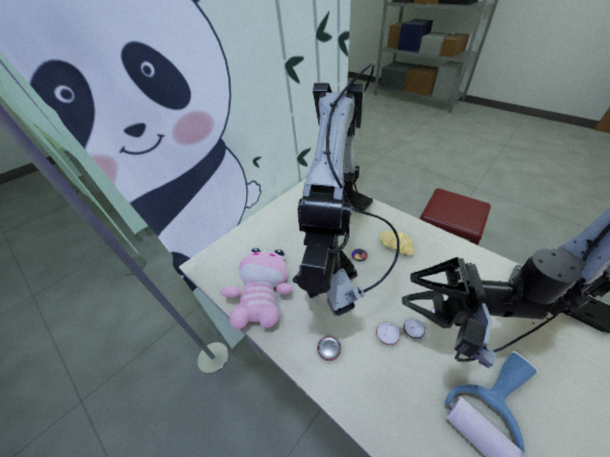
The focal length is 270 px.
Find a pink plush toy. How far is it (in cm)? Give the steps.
Pixel: (262, 305)
Edges: (257, 321), (270, 252)
Apparent size = sqrt((270 - 257)^2 + (321 - 252)^2) = 70 px
True size ≈ 16.6 cm
Distance = focal length * true size / apparent size = 270 * 16.6 / 70 = 64.0 cm
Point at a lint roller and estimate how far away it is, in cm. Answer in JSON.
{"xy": [469, 424], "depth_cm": 43.5}
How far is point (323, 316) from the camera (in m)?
0.62
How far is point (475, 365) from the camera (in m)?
0.54
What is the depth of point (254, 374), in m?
1.22
